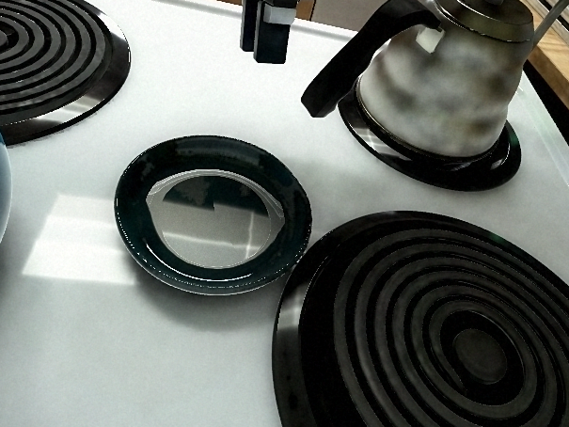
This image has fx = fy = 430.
Prompt: Length of the straight line joining the dark small dish at [213, 207] and the silver gooseneck kettle at [420, 81], in cm? No need to be exact. Format: JSON
Response: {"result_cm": 20}

Prompt: Can you tell me whether the silver gooseneck kettle at [420, 81] or the dark small dish at [213, 207] is closer to the camera? Format: JSON
Response: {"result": "dark small dish"}

Prompt: Range to the point at [85, 264], in cm? No need to be exact. Format: JSON
Response: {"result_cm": 26}

Prompt: Work out how far the point at [410, 85] is from the camera's viewpoint. (Unit: cm) No need to be exact. Format: JSON
Response: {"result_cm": 35}

